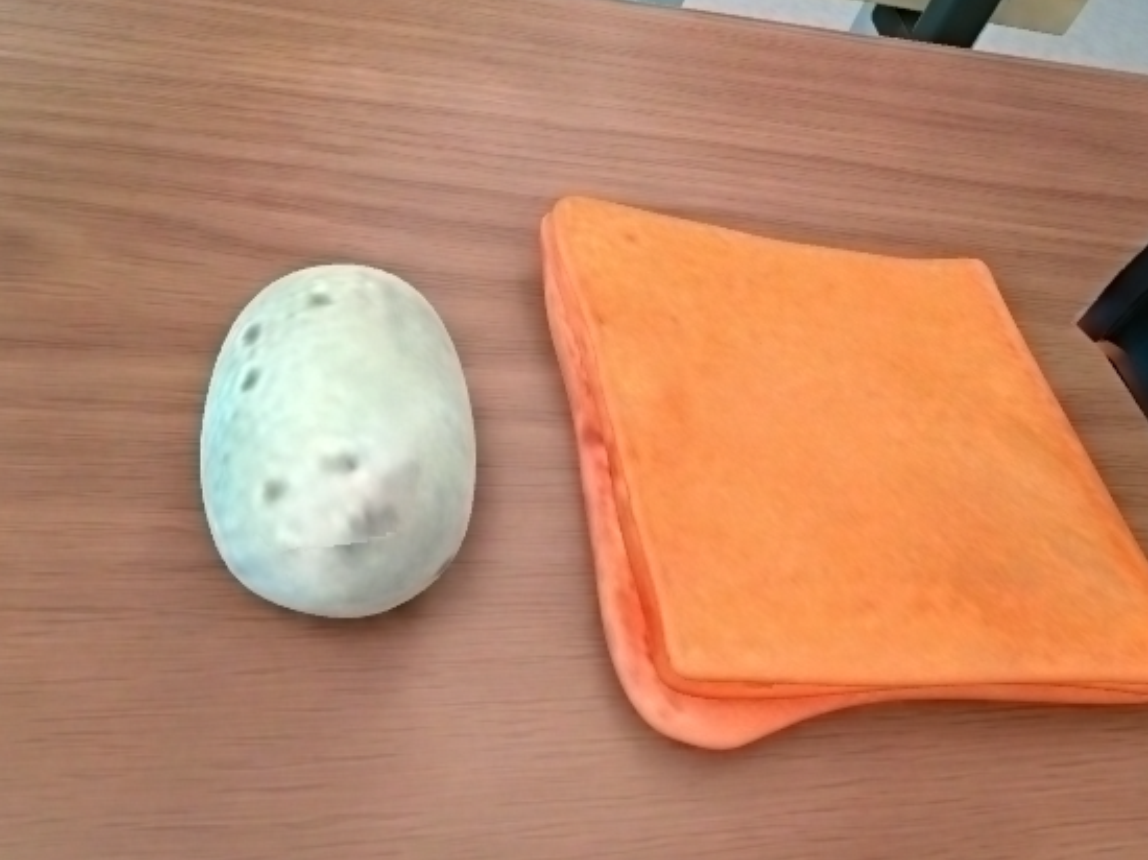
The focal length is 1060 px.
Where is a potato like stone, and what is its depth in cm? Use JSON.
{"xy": [303, 495], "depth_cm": 14.4}
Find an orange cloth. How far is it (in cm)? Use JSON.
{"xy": [936, 518], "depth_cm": 19.3}
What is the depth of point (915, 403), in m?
0.211
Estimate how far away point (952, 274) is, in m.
0.242
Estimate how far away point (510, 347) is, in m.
0.211
